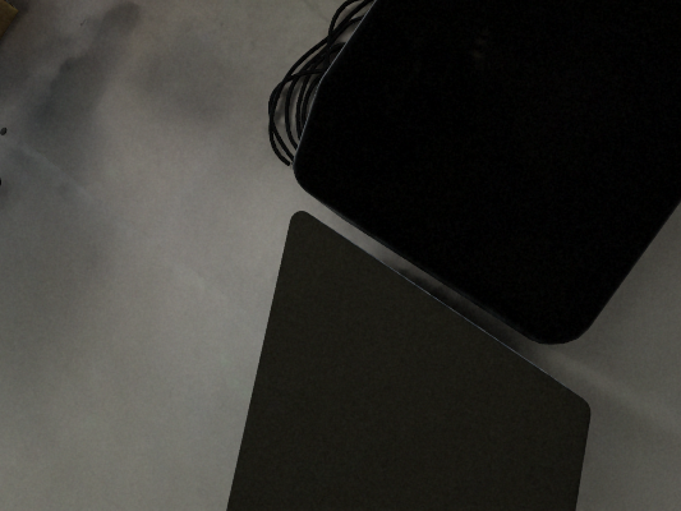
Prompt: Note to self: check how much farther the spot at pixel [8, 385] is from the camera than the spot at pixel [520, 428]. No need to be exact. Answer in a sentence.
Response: Subtracting the depth of the spot at pixel [520, 428] from that of the spot at pixel [8, 385] gives 46 cm.

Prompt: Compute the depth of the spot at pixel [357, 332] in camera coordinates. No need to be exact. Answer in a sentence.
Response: As far as I can tell, the spot at pixel [357, 332] is 36 cm from the camera.

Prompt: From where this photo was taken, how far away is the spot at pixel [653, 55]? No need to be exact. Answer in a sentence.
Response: The estimated depth of the spot at pixel [653, 55] from the camera is 37 cm.

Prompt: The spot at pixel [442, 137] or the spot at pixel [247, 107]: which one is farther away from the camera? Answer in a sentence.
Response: Ranking the spot at pixel [442, 137] and the spot at pixel [247, 107] by depth, the farther comes out as the spot at pixel [247, 107].

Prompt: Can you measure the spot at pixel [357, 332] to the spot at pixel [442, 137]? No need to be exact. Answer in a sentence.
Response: A straight line from the spot at pixel [357, 332] to the spot at pixel [442, 137] would be 19 cm long.

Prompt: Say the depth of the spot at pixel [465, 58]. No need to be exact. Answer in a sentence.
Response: The camera is separated from the spot at pixel [465, 58] by 43 cm.

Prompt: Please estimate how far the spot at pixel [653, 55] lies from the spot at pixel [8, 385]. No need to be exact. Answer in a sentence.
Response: The spot at pixel [8, 385] lies at a distance from the spot at pixel [653, 55] of about 96 cm.

